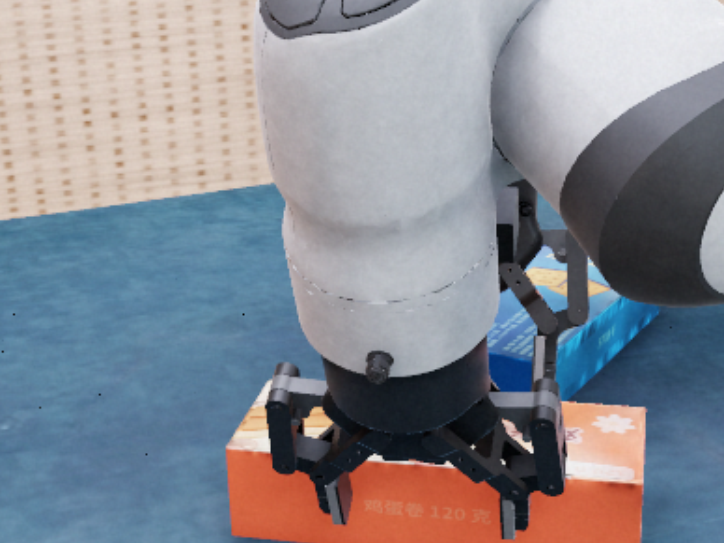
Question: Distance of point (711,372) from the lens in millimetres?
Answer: ~968 millimeters

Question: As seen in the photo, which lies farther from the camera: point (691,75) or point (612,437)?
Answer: Point (612,437)

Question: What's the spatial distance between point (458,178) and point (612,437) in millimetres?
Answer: ~299 millimeters

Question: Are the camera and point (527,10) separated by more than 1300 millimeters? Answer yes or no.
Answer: No

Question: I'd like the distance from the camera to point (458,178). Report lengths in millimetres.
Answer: ~510 millimeters

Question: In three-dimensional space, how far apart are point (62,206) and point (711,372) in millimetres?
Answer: ~938 millimeters

